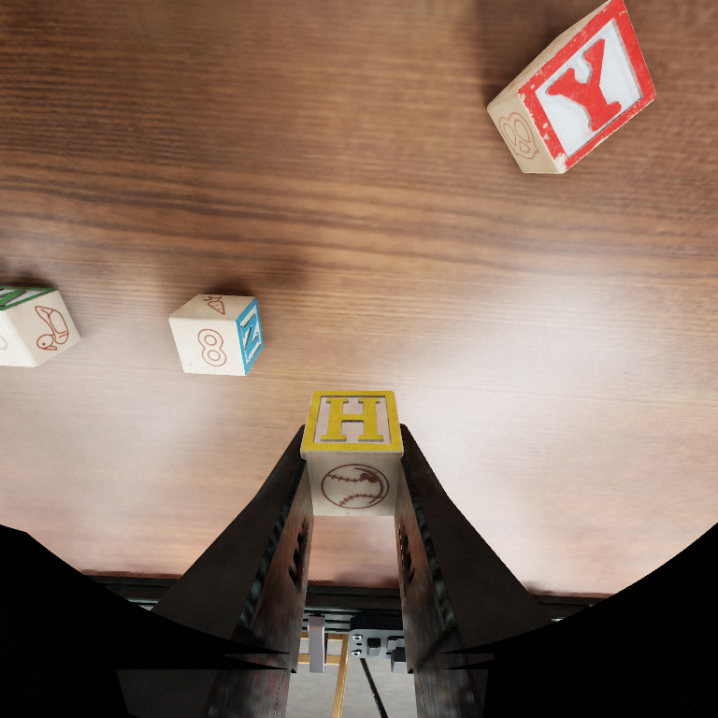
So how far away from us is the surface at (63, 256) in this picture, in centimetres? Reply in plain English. The estimated depth of the surface at (63, 256) from the camera is 15.4 cm.
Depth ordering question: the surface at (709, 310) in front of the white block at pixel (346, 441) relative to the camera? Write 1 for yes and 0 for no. 0
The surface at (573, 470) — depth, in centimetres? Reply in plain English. The surface at (573, 470) sits 22.3 cm from the camera.
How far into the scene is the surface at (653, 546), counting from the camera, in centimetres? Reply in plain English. In this image, the depth of the surface at (653, 546) is roughly 26.9 cm.
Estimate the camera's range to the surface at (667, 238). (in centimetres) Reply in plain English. The surface at (667, 238) appears at a camera distance of 14.3 cm.
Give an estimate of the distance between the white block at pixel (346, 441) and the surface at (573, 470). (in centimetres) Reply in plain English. The distance from the white block at pixel (346, 441) to the surface at (573, 470) is 21.0 cm.
